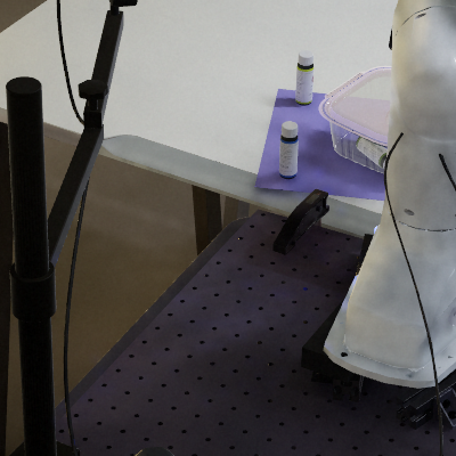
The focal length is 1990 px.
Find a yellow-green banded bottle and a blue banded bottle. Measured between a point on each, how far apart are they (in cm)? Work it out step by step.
Yellow-green banded bottle: pixel (308, 68), depth ≈ 278.0 cm
Blue banded bottle: pixel (291, 144), depth ≈ 262.0 cm
Gap across the image ≈ 11.4 cm
Depth gap = 278.0 − 262.0 = 16.0 cm
Total distance = √(gap across the image² + depth gap²) = √(11.4² + 16.0²) = 19.6 cm
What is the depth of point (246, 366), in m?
2.281
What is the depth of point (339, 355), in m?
2.200
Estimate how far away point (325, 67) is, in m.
2.911
